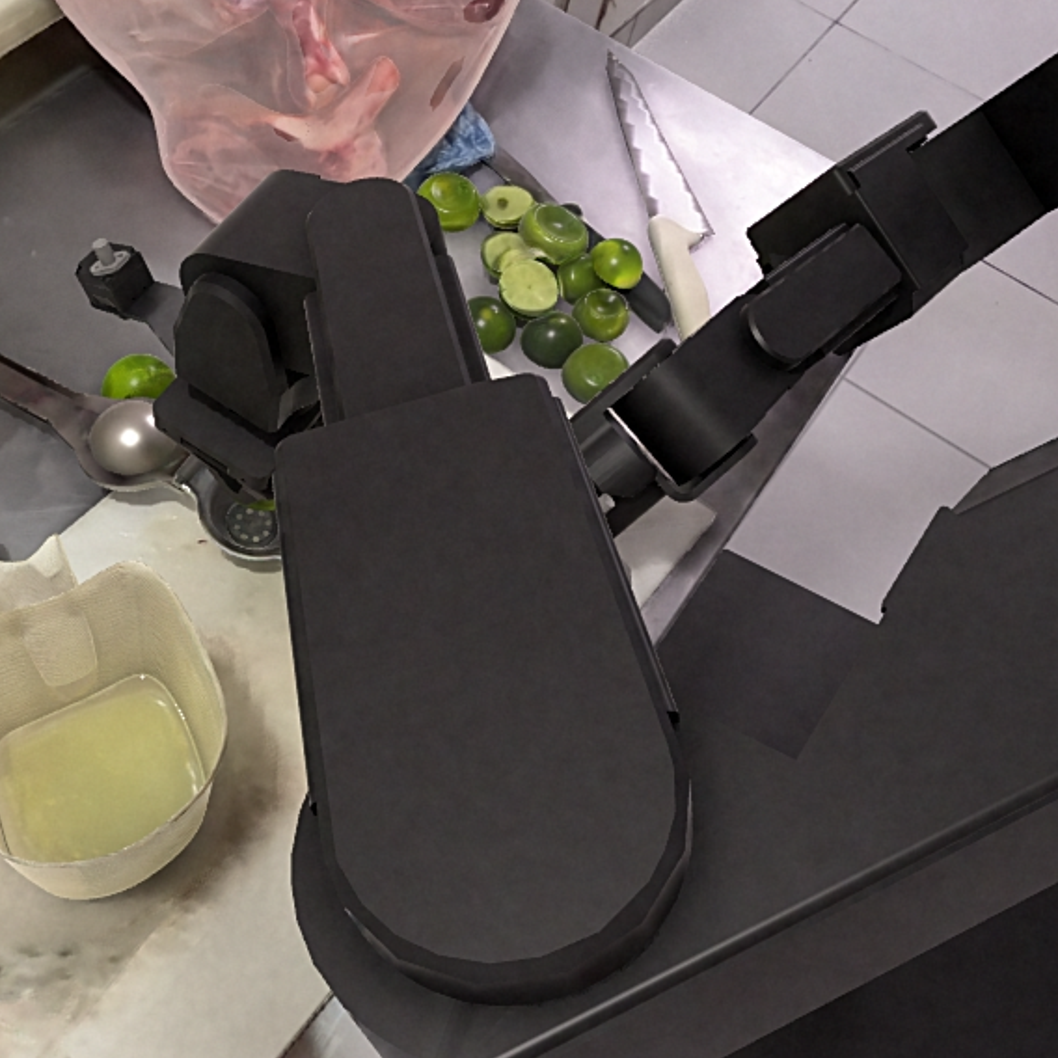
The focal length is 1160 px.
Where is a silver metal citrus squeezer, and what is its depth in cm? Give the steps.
Pixel: (123, 451)
Edges: (86, 474), (126, 398)
Size in pixels = sqrt((126 - 86)^2 + (474 - 398)^2) = 86 px
True size: about 5.1 cm
Depth = focal length * true size / size in pixels = 1160 * 5.1 / 86 = 68.8 cm
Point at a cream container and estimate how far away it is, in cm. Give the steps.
Pixel: (51, 716)
Edges: (5, 562), (143, 880)
Size in pixels = sqrt((143 - 5)^2 + (880 - 562)^2) = 347 px
True size: about 16.4 cm
Depth = focal length * true size / size in pixels = 1160 * 16.4 / 347 = 54.8 cm
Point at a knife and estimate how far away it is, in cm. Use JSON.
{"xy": [671, 231], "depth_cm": 86.2}
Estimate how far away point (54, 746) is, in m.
0.60
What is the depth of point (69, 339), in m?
0.77
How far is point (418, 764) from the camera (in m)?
0.25
